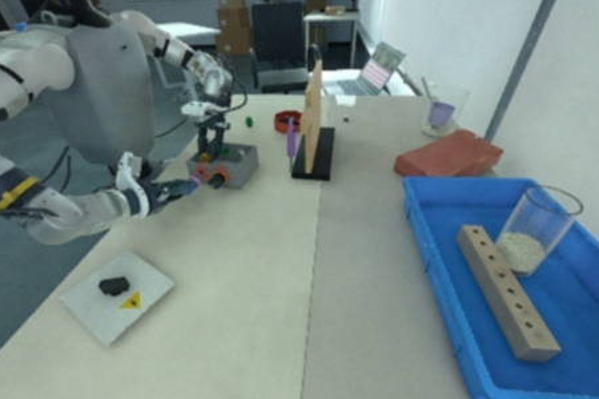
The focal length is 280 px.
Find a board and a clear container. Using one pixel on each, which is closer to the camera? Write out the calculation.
Board: at (308, 156), depth ≈ 60.4 cm
Clear container: at (442, 108), depth ≈ 73.1 cm
Depths: 60.4 < 73.1
Answer: board
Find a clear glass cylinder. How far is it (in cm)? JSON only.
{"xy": [517, 238], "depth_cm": 38.8}
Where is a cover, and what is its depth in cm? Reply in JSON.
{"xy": [109, 302], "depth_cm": 39.7}
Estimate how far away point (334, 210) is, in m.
0.558
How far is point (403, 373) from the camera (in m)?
0.327
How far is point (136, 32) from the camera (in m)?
0.612
